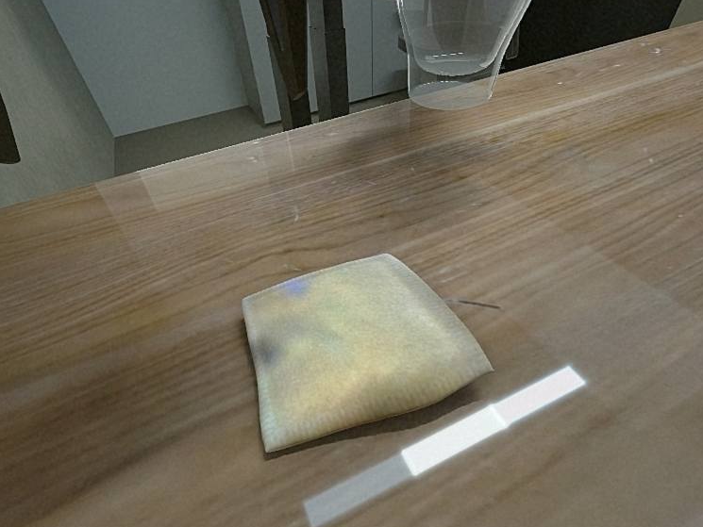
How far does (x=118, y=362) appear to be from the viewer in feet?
0.631

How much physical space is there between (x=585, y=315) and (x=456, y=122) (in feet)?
0.805

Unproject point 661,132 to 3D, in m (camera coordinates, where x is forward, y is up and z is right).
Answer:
(0.341, 0.114, 0.269)

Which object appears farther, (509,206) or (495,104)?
(495,104)

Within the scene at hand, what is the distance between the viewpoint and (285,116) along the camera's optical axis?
0.819 m

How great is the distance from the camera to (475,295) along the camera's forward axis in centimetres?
21.6

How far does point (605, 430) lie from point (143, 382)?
211 millimetres

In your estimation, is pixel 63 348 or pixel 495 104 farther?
pixel 495 104

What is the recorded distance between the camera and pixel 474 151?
0.335 m

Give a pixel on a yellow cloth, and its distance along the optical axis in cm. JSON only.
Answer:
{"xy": [317, 351], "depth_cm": 17.7}

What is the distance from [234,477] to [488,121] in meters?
0.370

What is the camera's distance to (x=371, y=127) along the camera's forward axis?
0.382m

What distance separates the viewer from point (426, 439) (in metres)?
0.160

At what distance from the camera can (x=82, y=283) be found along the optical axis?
0.778 ft

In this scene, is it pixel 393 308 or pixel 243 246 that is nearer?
pixel 393 308

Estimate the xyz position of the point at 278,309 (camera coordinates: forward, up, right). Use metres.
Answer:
(0.193, -0.024, -0.038)

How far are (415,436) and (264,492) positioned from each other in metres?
0.066

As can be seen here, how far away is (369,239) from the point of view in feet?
0.838
